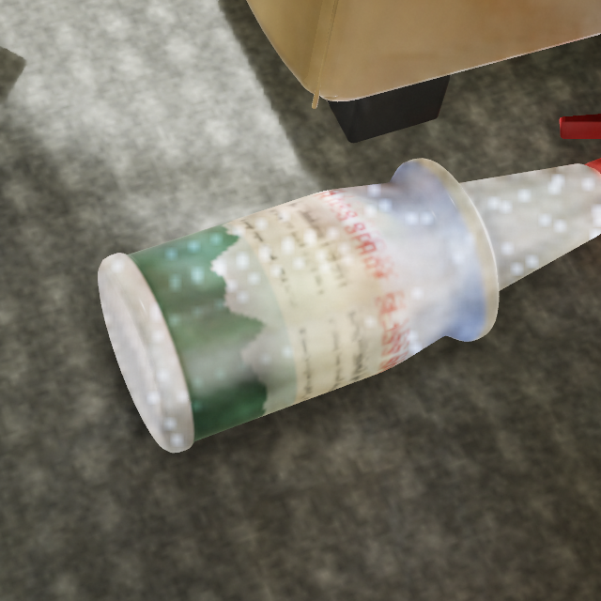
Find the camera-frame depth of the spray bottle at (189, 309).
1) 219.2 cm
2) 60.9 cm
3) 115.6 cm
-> 2)
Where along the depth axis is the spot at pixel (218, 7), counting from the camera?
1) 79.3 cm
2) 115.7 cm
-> 1)
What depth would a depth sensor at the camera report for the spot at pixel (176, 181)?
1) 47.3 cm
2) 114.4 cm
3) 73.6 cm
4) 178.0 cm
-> 3)
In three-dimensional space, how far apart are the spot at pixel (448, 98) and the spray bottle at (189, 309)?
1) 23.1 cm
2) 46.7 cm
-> 1)
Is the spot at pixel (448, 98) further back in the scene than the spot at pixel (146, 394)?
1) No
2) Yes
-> 2)
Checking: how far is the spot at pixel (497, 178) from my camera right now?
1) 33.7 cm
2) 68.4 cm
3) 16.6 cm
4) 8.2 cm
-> 2)
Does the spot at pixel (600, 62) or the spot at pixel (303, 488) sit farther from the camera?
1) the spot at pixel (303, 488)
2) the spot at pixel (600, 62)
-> 2)
